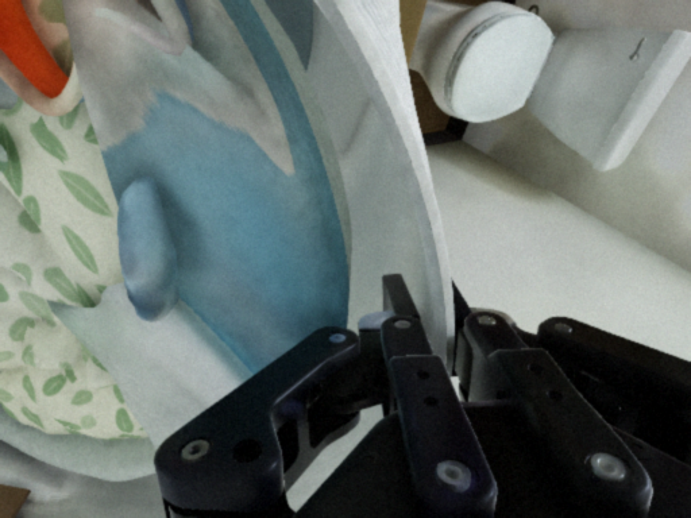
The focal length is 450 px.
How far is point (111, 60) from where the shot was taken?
0.103m

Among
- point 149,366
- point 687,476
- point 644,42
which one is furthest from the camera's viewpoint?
point 644,42

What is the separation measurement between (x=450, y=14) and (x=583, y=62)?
515mm

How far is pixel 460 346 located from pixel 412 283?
68mm

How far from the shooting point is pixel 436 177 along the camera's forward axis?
6.091 ft

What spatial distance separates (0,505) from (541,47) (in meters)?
1.738

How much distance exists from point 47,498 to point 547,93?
185.3 cm

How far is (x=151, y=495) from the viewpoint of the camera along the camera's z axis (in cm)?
29.3

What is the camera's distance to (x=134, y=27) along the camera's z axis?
0.097 meters

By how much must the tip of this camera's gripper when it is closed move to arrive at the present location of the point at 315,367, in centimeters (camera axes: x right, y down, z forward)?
(-3.3, 1.2, -6.5)

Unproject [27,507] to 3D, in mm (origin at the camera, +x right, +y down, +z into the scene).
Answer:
(-200, 157, 284)

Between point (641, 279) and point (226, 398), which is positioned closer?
point (226, 398)

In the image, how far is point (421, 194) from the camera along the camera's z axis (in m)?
0.099

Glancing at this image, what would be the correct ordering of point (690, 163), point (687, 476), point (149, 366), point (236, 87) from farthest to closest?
point (690, 163), point (149, 366), point (236, 87), point (687, 476)

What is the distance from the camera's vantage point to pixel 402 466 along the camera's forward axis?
8.2 centimetres

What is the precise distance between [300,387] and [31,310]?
19.2 centimetres

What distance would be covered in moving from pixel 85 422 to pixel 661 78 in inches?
70.77

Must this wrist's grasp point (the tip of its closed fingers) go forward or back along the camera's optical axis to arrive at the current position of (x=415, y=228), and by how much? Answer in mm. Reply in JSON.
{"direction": "forward", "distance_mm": 24}

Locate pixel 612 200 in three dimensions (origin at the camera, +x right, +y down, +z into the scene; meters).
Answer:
(1.067, -0.235, 1.806)

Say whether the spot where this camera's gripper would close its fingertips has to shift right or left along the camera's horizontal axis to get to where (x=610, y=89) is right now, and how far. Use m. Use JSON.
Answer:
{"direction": "right", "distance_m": 0.872}

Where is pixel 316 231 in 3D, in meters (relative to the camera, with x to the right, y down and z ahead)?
(-0.008, -0.007, 0.121)

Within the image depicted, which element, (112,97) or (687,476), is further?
(112,97)

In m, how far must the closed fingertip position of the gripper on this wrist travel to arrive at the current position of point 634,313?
1.500

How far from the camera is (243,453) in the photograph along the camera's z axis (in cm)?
8.5

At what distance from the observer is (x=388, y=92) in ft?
0.287

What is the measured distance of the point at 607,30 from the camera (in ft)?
4.947

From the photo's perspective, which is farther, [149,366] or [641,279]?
[641,279]
